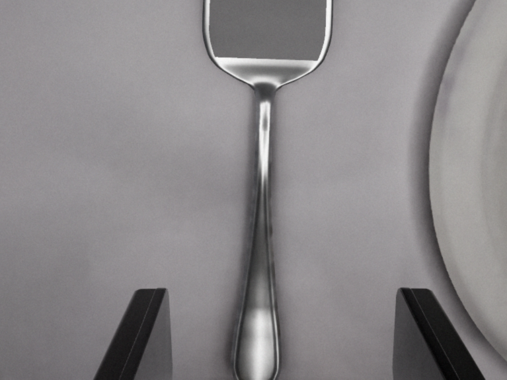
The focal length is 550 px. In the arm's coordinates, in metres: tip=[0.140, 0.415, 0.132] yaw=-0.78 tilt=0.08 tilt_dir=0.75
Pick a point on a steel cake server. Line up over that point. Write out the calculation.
Steel cake server: pixel (260, 28)
Where the gripper would land: (274, 199)
Error right in the image ≈ -0.005 m
Error up in the image ≈ 0.064 m
Image right, in the arm's axes = (cos(yaw), sin(yaw)) = (cos(-0.78), sin(-0.78)) = (0.711, -0.703)
Image up, in the arm's axes = (-sin(yaw), cos(yaw)) = (0.703, 0.711)
Move = error right · image right + error up · image up = -0.005 · (0.711, -0.703) + 0.064 · (0.703, 0.711) = (0.041, 0.049) m
Goal = tip + move = (0.140, 0.415) + (0.041, 0.049) = (0.181, 0.464) m
Length of the move = √(0.041² + 0.049²) = 0.064 m
Lined up before moving (within 0.02 m)? 0.064 ≥ 0.02, so no
